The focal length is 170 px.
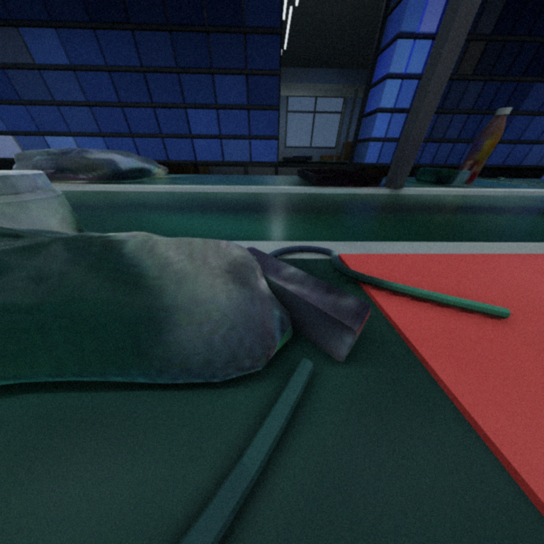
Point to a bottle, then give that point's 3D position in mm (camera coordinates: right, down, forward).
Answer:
[473,156], at (666, -383, 554)

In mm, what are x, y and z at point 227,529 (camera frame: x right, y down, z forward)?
(-10, 60, 39)

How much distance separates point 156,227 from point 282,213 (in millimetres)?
201

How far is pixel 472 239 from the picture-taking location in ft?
0.72

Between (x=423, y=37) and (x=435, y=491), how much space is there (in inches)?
75.78

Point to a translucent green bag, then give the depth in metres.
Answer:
(156, 330), 0.054 metres

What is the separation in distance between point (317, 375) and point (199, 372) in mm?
45

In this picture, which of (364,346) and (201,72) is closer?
(364,346)

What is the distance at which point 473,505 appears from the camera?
0.04 metres

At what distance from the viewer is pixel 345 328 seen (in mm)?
61

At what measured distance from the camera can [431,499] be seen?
0.141 ft

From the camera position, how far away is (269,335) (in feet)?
0.21

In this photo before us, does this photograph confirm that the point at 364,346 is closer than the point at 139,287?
No

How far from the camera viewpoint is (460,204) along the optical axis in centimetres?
38.8

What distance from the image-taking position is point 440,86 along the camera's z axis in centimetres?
36.2

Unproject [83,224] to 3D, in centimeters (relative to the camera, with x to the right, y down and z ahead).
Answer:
(-28.0, -7.1, 24.9)

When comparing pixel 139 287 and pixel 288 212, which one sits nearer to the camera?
pixel 139 287

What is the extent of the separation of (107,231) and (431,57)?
706mm

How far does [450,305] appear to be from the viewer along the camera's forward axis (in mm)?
93
